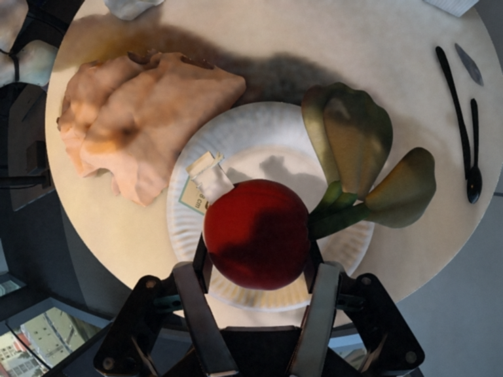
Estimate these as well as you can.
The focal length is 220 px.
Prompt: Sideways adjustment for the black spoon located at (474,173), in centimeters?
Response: 29.0 to the right

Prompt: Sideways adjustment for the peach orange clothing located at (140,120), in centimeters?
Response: 12.3 to the left

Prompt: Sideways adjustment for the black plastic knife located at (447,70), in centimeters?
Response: 26.2 to the right

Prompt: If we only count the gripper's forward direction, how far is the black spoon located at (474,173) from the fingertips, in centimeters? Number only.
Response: 5.0

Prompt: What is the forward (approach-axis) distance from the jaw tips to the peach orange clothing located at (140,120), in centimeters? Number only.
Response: 9.8

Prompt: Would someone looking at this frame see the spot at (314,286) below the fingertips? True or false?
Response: true

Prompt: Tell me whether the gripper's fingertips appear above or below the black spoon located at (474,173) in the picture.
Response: below

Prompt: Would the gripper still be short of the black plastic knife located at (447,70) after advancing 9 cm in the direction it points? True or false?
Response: true

